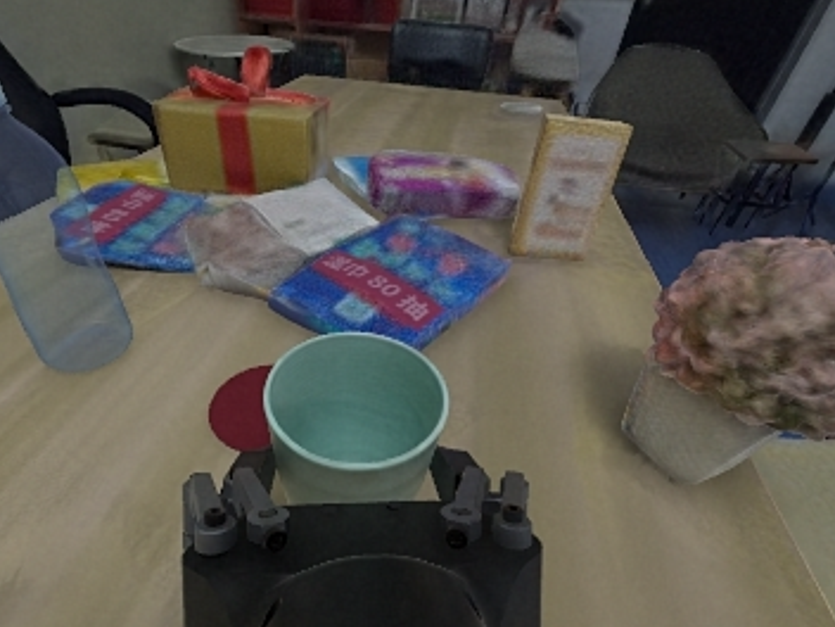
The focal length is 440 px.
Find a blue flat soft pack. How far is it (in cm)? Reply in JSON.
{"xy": [428, 283], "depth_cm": 45.7}
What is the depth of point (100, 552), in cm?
26.3
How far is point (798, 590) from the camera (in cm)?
26.5
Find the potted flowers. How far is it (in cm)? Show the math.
Location: (802, 324)
Edge pixels: (735, 242), (797, 434)
Apparent size = √((797 − 735)² + (434 − 242)²) = 202 px
Actual size ≈ 11.3 cm
Distance from the camera = focal length × actual size / apparent size = 440 × 11.3 / 202 = 24.6 cm
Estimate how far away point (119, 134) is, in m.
1.758
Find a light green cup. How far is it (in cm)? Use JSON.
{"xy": [347, 433], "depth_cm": 26.3}
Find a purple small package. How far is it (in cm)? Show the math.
Location: (485, 195)
Edge pixels: (367, 182), (519, 191)
Apparent size = √((519 − 367)² + (191 − 182)²) = 152 px
Actual size ≈ 21.4 cm
Distance from the camera = focal length × actual size / apparent size = 440 × 21.4 / 152 = 61.9 cm
